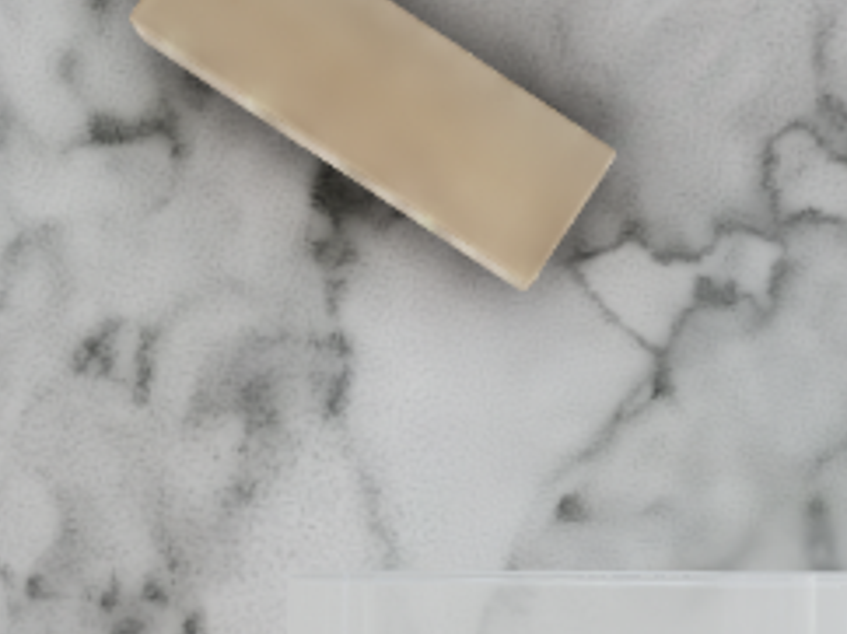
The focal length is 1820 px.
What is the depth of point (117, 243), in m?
0.303
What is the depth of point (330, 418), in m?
0.305
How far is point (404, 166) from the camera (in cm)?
28.6
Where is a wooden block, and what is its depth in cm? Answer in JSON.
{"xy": [295, 68], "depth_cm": 28.5}
